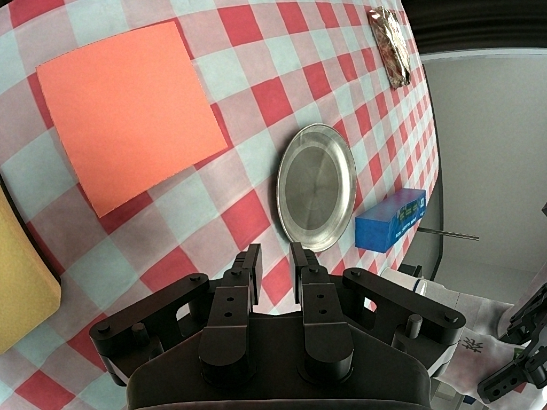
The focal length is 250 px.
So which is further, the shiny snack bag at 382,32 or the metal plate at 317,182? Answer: the shiny snack bag
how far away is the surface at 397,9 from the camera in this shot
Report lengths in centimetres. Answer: ~45.0 centimetres
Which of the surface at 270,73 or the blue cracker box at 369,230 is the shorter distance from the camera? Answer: the surface at 270,73
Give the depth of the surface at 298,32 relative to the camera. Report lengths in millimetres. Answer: ~238 millimetres
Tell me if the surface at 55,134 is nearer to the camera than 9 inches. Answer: yes
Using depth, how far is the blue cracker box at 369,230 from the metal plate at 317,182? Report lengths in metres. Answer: ~0.116 metres
